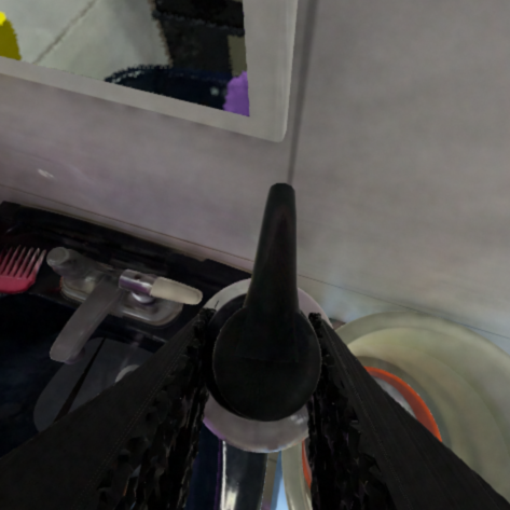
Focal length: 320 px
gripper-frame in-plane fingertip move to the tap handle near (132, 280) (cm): 13.9 left; 11.8 down
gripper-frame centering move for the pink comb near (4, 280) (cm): 33.0 left; 16.4 down
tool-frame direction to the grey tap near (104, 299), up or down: down
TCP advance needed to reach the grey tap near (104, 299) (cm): 19.2
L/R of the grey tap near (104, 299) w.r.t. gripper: left
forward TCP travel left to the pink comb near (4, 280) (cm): 23.1
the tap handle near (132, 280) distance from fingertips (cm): 25.3
